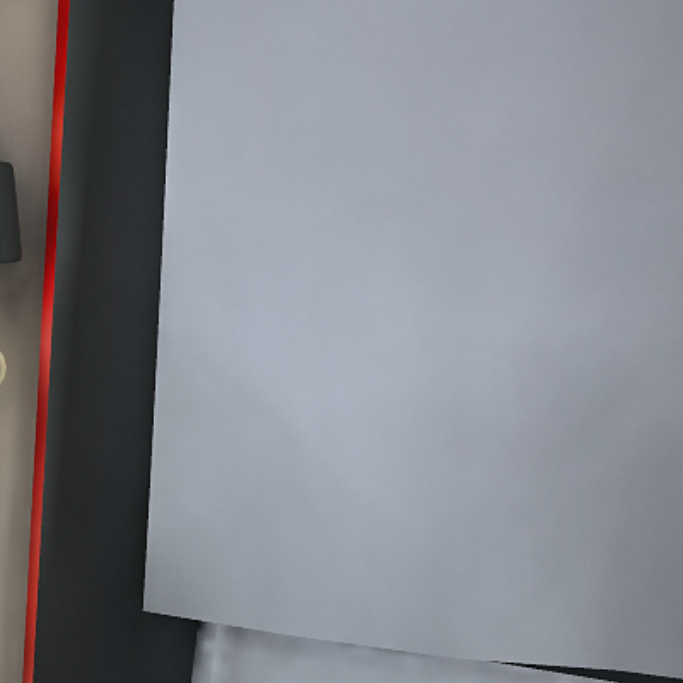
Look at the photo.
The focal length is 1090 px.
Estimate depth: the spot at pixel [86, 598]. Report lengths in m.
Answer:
0.250 metres
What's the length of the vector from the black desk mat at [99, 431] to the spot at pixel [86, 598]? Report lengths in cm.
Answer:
4.0 centimetres
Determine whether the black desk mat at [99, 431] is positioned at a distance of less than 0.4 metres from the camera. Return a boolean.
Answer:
true
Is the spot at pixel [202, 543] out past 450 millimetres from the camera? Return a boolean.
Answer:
false
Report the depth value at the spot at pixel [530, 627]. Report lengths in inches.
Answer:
9.2 inches
